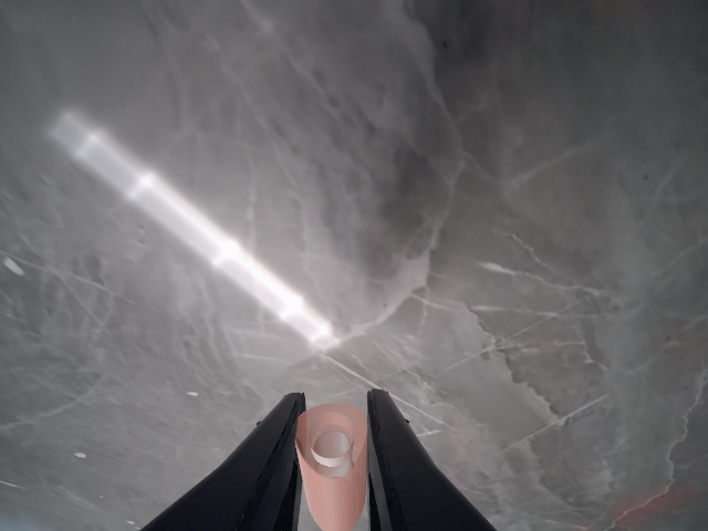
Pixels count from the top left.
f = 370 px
### Between pixel (x=578, y=439) and pixel (x=385, y=257), what's closest to the camera?
pixel (x=385, y=257)

### I want to know how far pixel (x=23, y=69) is from the camera.
roughly 3.1 inches

### In three-dimensional space, how far apart are pixel (x=363, y=521) and pixel (x=207, y=121)?
roughly 8.6 inches

### Which of the two, pixel (x=363, y=521) or pixel (x=207, y=121), is further from the camera?
pixel (x=363, y=521)

